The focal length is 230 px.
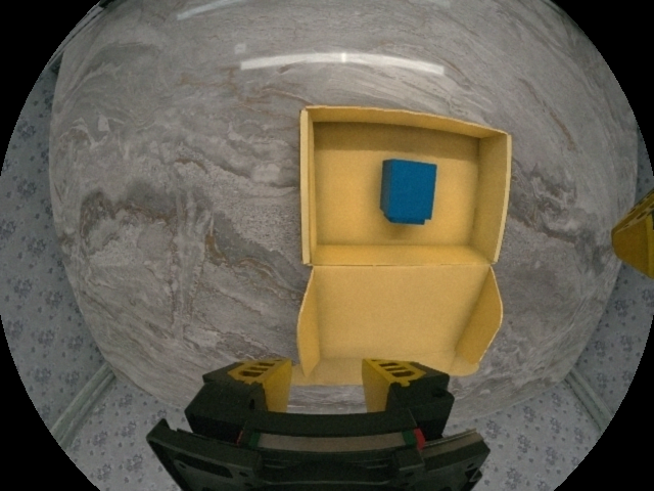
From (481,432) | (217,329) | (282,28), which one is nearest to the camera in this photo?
(282,28)

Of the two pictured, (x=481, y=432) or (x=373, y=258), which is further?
(x=481, y=432)

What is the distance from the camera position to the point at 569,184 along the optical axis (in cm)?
15.6

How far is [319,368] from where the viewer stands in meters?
0.201

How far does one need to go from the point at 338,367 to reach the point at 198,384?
0.795 ft

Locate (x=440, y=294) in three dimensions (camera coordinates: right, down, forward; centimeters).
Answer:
(8.8, 3.8, 16.1)

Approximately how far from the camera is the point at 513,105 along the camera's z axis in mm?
139

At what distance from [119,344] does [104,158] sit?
0.319 metres

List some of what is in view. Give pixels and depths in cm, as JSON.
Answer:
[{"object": "small blue block", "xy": [412, 194], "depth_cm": 14.2}]

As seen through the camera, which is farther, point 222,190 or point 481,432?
point 481,432

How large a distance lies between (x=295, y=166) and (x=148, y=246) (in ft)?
0.603

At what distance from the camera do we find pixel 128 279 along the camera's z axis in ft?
0.710

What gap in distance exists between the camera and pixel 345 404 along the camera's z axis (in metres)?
0.266

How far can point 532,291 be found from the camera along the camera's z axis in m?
0.201

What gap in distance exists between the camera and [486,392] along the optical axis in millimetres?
267

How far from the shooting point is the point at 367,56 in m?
0.139

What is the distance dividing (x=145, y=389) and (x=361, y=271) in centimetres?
52.0

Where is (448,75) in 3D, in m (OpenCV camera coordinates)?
(0.102, -0.144, 0.138)
